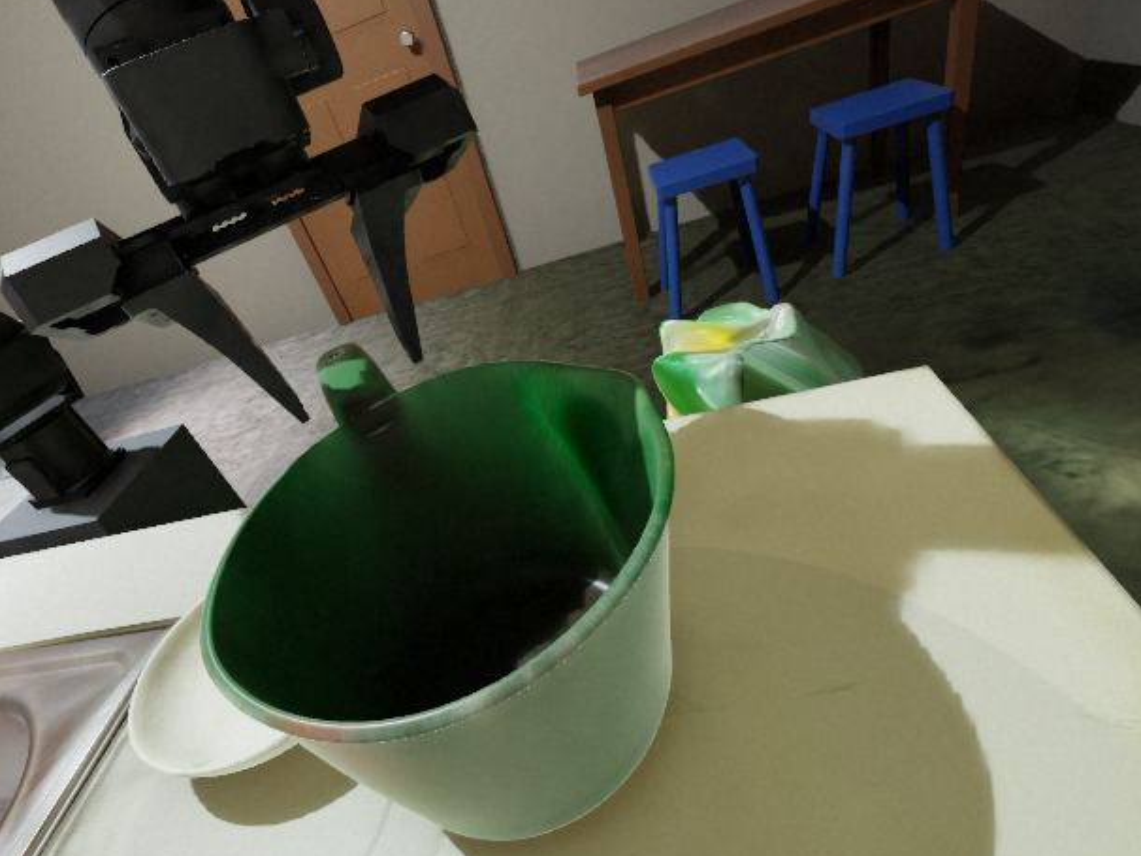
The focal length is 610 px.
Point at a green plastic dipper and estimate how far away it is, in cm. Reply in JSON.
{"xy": [456, 574], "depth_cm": 28.5}
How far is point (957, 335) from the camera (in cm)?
148.8
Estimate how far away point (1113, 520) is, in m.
1.00
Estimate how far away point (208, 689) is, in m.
0.29
